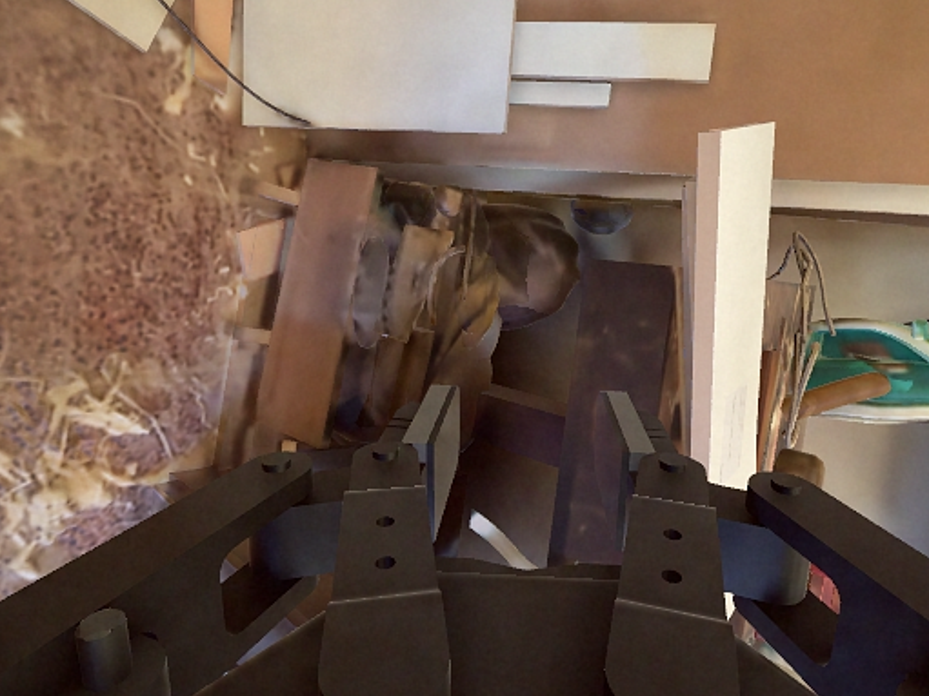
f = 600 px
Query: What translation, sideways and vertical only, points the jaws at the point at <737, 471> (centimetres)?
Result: right by 17.7 and down by 18.5
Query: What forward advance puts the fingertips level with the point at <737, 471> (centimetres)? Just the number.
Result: 33.4
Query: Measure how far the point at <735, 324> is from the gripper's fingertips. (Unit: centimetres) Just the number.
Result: 34.6
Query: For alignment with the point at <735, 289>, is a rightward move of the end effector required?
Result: Yes.
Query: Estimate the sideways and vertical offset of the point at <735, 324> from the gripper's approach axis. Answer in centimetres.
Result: right by 15.5 and down by 4.9
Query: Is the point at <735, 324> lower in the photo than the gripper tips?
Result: No.
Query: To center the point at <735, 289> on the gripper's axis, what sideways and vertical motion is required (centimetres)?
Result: right by 15.1 and down by 2.1
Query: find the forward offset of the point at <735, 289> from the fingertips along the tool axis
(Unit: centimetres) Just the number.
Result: 30.0
